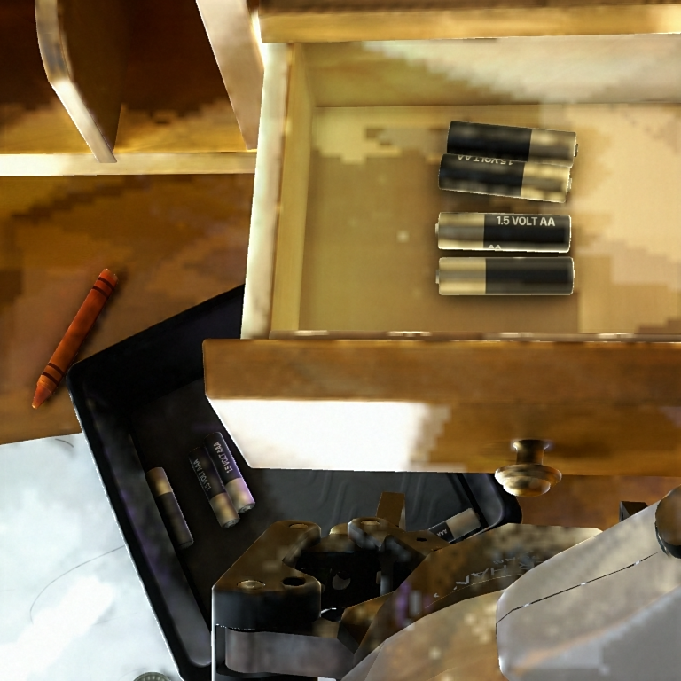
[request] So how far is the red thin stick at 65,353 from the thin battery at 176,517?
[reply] Straight line: 0.119 m.
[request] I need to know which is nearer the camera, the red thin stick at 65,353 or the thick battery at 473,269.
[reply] The thick battery, I think.
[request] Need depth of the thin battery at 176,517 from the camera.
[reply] About 0.566 m.
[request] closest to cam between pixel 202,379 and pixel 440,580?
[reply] pixel 440,580
